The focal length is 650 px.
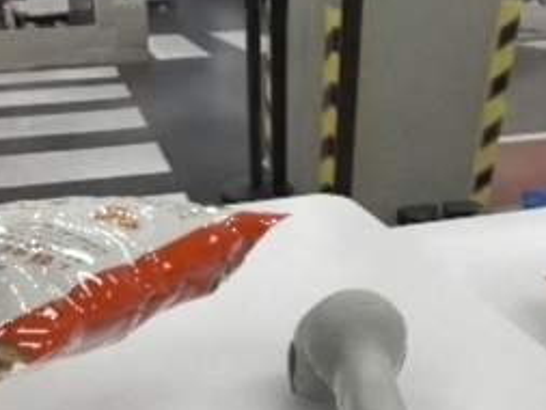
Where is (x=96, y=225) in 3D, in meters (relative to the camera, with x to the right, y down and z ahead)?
(-0.063, 0.007, 0.226)

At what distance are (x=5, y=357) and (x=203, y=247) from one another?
110 mm

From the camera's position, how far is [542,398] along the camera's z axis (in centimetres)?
41.1

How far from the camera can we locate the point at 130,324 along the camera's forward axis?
204mm

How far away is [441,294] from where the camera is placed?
21.09 inches

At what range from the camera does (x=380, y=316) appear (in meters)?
0.349

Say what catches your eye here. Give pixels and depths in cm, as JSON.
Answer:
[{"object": "red snack bag", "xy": [130, 275], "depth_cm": 20.8}]

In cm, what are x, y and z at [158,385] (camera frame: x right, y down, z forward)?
(-7.6, 11.9, 41.6)

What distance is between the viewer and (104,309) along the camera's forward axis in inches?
7.29

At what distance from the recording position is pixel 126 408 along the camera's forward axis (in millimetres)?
392

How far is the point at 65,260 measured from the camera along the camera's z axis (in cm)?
19.4

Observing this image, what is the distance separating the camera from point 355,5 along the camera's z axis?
1.536 metres
